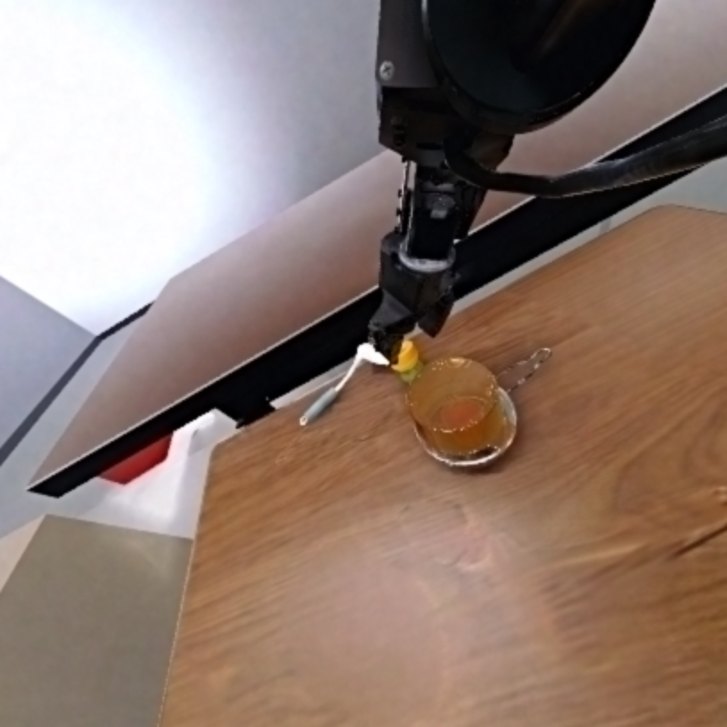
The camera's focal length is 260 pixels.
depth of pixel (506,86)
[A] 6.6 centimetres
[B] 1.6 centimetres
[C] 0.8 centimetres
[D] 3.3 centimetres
[A]

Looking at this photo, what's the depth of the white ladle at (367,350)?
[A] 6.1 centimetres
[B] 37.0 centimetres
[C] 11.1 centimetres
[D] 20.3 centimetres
[B]

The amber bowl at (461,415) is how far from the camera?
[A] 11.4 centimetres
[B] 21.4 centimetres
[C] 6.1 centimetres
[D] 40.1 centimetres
[B]

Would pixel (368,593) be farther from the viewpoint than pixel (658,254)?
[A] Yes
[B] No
[B]

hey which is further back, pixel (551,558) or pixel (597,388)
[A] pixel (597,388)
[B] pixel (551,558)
[A]

